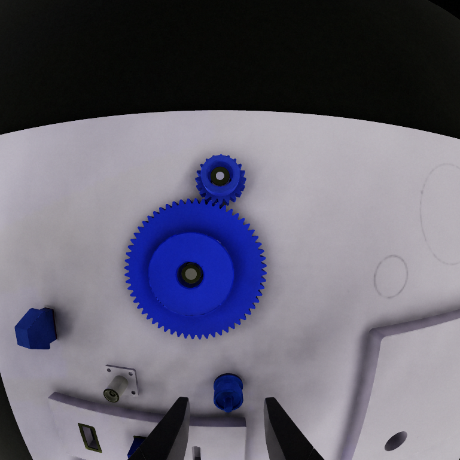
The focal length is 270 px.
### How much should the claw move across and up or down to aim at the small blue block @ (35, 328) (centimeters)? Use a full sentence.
Along its own axes, the gripper should go toward the small blue block @ (35, 328) by 9.3 cm to the left and 2.8 cm up.

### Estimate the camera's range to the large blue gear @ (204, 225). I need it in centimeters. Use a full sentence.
Seen from the camera, the large blue gear @ (204, 225) lies at a depth of 11.2 cm.

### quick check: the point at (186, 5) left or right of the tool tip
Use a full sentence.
To center on the point at (186, 5), the arm must translate left.

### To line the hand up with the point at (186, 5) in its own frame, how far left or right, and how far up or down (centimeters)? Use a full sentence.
To line the gripper up with the point at (186, 5) in its own frame, it should move 2.7 cm to the left and 21.0 cm up.

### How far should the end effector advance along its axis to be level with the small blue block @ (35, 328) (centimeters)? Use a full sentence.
The axial distance from the jaws to the small blue block @ (35, 328) is 0.7 cm.

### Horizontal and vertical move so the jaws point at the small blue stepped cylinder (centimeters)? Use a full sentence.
The planar move that aligns the end effector with the small blue stepped cylinder is 0.1 cm to the left and 0.4 cm up.

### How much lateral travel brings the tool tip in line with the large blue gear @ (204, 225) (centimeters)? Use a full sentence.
Measured left/right from the fingertips, the large blue gear @ (204, 225) sits 0.9 cm to the left.

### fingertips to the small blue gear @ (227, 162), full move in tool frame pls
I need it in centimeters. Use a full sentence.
To bring the fingertips to the small blue gear @ (227, 162), the gripper must move 0.0 cm to the right, 10.0 cm up and 2.8 cm forward.

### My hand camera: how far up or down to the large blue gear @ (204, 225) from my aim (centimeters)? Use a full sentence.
Looking through the wrist camera, the vertical separation between the gripper's forward line and the large blue gear @ (204, 225) is 7.4 cm up.

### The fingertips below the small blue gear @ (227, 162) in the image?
Yes.

